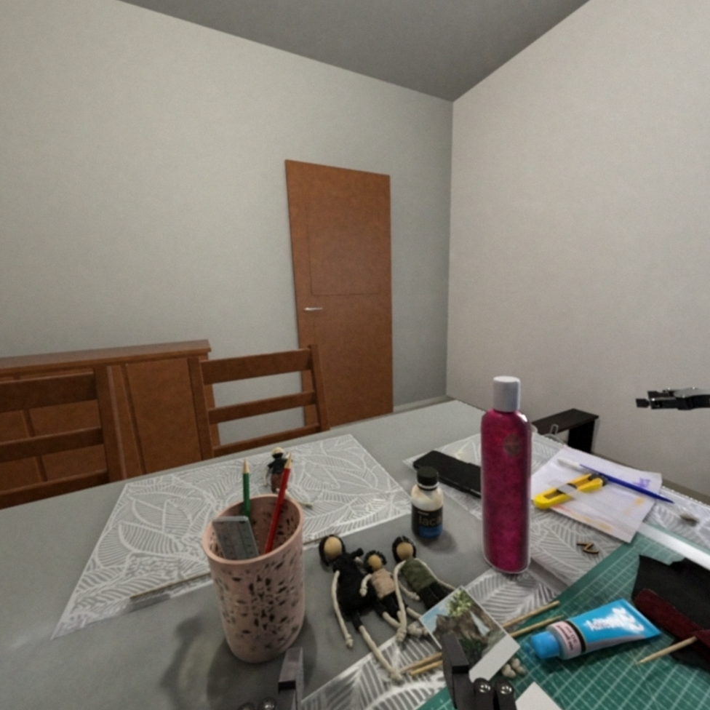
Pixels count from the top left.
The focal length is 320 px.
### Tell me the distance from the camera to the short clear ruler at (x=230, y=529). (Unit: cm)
25.6

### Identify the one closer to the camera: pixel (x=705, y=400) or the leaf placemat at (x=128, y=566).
leaf placemat at (x=128, y=566)

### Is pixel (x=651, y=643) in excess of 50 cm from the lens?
No

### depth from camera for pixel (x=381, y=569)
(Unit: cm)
36.6

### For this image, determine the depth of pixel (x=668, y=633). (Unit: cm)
29.6

